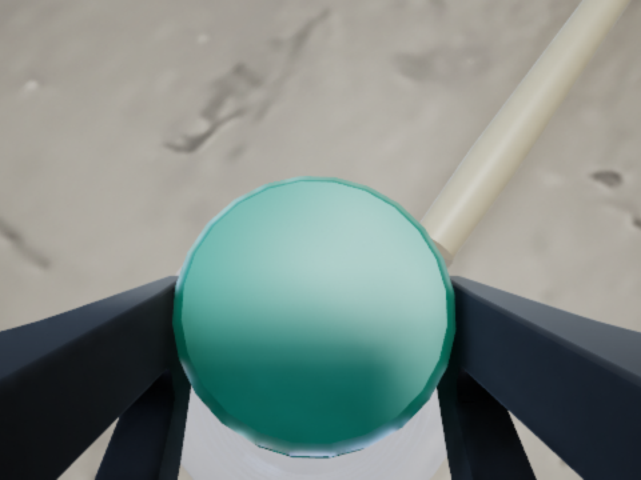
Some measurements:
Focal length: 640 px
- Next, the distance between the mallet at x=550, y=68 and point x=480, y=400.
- 0.284 m.
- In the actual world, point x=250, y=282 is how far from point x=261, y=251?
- 0.004 m.
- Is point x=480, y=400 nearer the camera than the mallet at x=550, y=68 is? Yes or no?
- Yes.
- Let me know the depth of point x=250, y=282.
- 0.077 m.
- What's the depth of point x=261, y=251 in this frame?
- 0.078 m.
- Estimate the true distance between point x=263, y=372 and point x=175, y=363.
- 0.014 m.
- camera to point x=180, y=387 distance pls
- 0.084 m.
